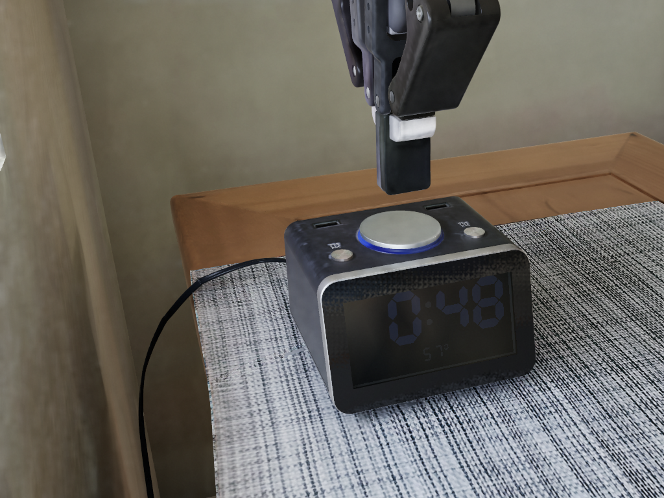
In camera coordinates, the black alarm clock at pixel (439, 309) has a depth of three hundred thirty-five millimetres.
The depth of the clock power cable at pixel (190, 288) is four hundred fifty-one millimetres.
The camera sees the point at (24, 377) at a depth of three hundred nineteen millimetres.
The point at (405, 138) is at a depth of three hundred twenty millimetres.
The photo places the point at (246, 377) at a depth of three hundred seventy-two millimetres.
